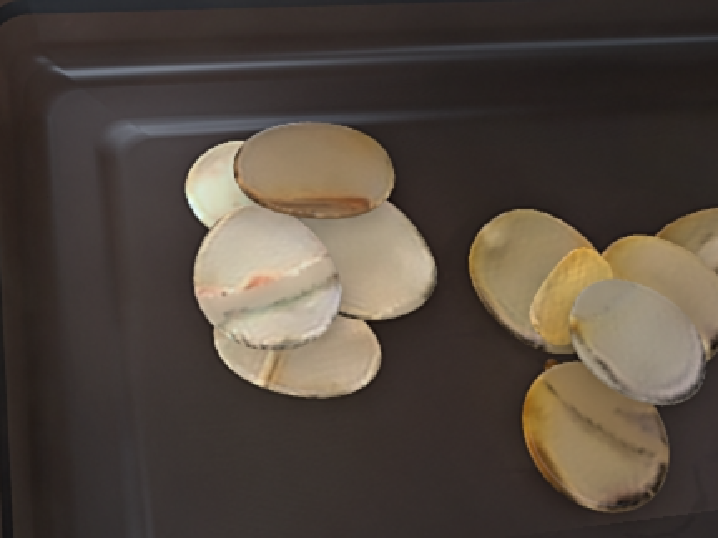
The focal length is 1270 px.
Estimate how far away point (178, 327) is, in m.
0.37
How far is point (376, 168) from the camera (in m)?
0.39
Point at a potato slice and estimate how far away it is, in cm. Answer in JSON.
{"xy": [595, 430], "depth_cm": 37.1}
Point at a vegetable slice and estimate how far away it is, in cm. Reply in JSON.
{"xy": [276, 279], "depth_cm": 37.0}
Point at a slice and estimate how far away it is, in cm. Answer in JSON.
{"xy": [554, 261], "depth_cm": 39.0}
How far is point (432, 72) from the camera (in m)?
0.42
